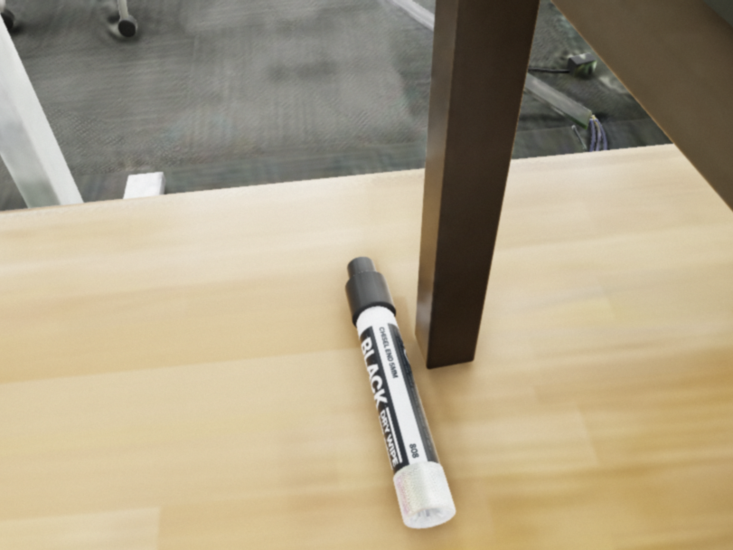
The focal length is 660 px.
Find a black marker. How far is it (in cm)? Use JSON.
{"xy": [409, 444], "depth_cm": 23.4}
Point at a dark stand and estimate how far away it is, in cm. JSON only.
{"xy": [491, 93], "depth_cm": 17.7}
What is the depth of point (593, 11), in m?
0.08
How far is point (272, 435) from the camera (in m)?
0.26
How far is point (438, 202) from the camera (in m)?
0.21
